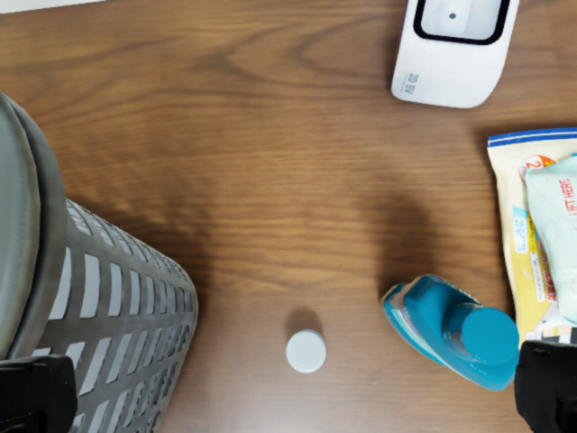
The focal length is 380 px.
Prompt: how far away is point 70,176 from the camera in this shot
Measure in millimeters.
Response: I'd estimate 413 mm.

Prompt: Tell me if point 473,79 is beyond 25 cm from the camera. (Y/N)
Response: Y

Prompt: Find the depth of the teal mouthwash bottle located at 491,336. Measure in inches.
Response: The teal mouthwash bottle located at 491,336 sits about 7.0 in away.

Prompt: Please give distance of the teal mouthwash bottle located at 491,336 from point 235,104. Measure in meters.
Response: ~0.328 m

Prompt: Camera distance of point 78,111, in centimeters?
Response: The depth is 43.1 cm.

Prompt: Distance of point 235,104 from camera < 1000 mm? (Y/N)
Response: Y

